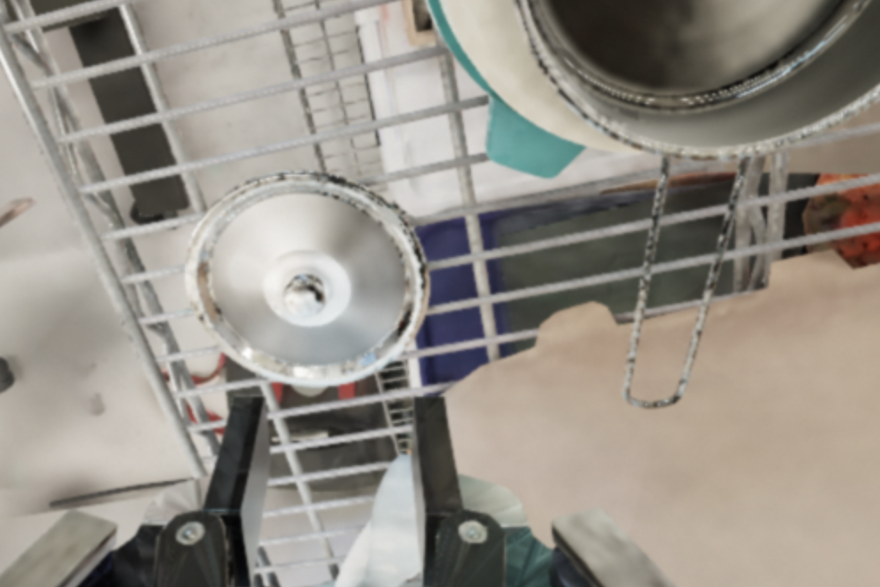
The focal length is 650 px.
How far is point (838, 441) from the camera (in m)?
0.234
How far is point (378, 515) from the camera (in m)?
0.287
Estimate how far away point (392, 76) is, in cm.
62.4
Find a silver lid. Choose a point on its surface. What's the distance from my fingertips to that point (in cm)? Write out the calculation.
Where the fingertips would meet: pixel (340, 425), depth ≈ 16.0 cm
Silver lid: pixel (325, 275), depth ≈ 25.9 cm
Forward = object depth - fingertip depth = 25.9 - 16.0 = 9.9 cm
Right of the fingertips ≈ -0.9 cm
Down from the fingertips ≈ -4.0 cm
Distance = sqrt(forward^2 + right^2 + down^2) = sqrt(9.9^2 + (-0.9)^2 + (-4.0)^2) = 10.7 cm
